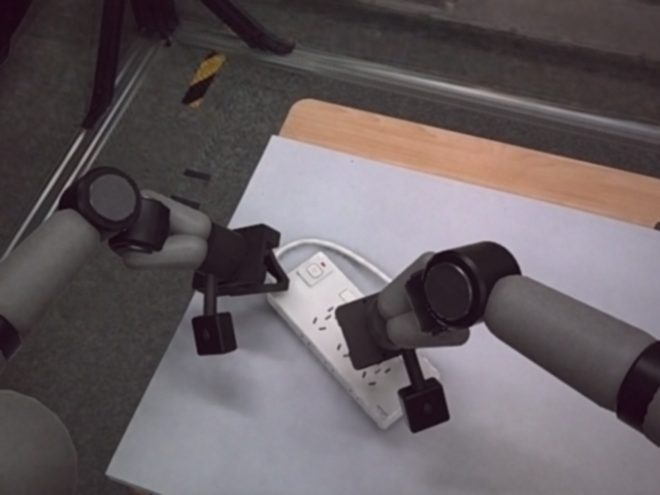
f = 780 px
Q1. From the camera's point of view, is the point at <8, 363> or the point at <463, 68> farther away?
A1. the point at <463, 68>

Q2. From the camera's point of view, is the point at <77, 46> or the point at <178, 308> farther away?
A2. the point at <77, 46>

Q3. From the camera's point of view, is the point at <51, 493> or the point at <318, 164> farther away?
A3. the point at <318, 164>

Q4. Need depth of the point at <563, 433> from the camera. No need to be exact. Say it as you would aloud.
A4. eighty-five centimetres

